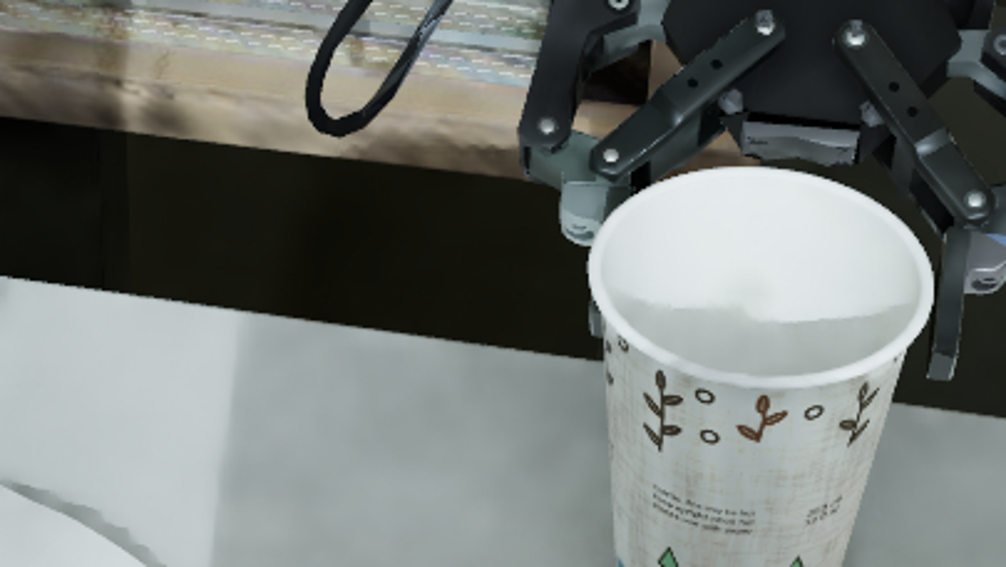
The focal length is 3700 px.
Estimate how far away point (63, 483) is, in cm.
103.8
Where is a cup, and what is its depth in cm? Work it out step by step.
Pixel: (716, 349)
Opposite edges: (608, 425), (891, 399)
Apparent size = sqrt((891 - 608)**2 + (425 - 399)**2) = 284 px
Physical size ~ 7.4 cm
Distance from the camera = focal length * physical size / apparent size = 3700 * 7.4 / 284 = 96.4 cm
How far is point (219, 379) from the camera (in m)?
1.08
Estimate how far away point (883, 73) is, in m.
1.02
